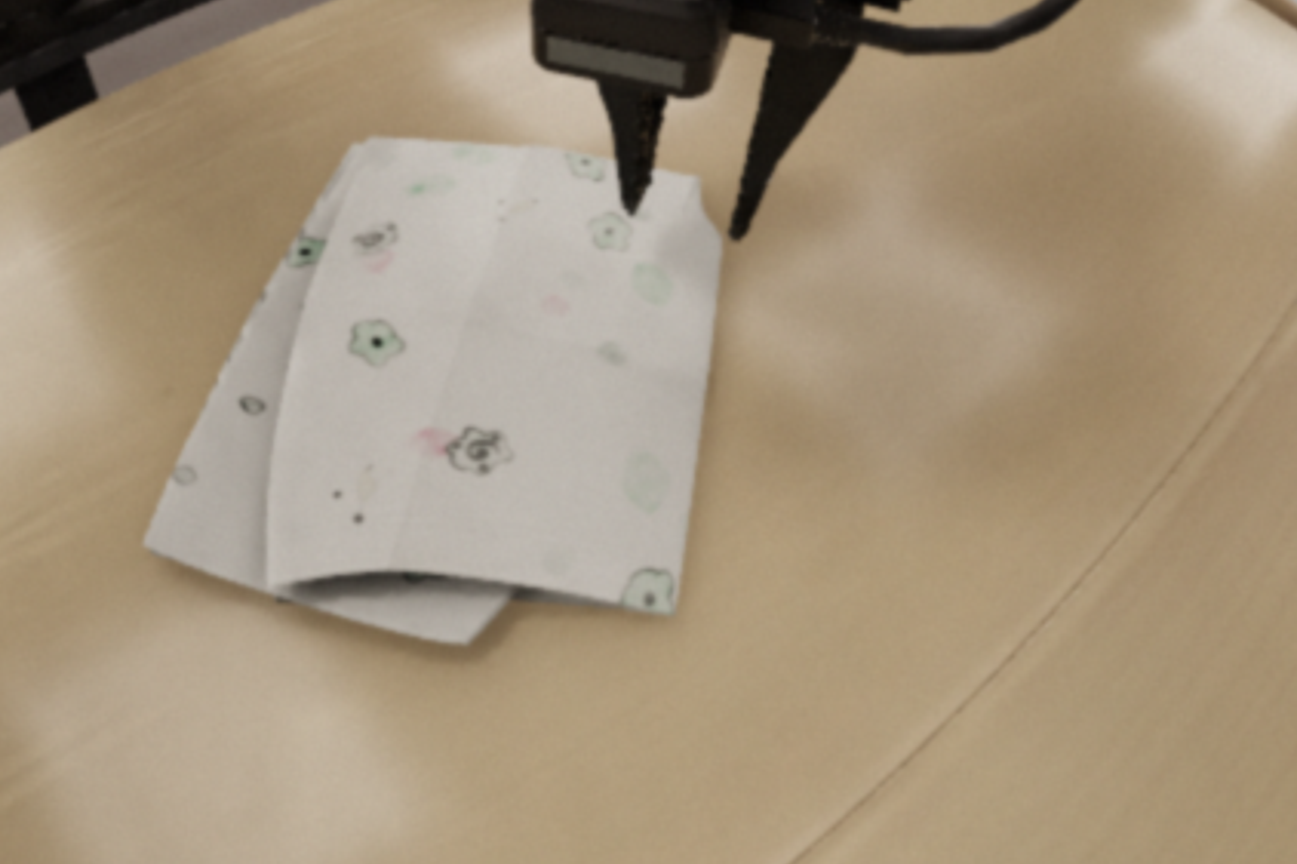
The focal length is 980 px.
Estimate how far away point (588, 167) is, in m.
0.349
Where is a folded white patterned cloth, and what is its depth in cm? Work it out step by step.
Position in the image: (431, 339)
Edge pixels: (227, 356), (700, 423)
Size in pixels = sqrt((700 - 227)**2 + (423 - 356)**2) = 478 px
Physical size ~ 14.7 cm
Distance = focal length * physical size / size in pixels = 980 * 14.7 / 478 = 30.1 cm
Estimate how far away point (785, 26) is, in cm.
19.6
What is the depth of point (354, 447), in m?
0.261
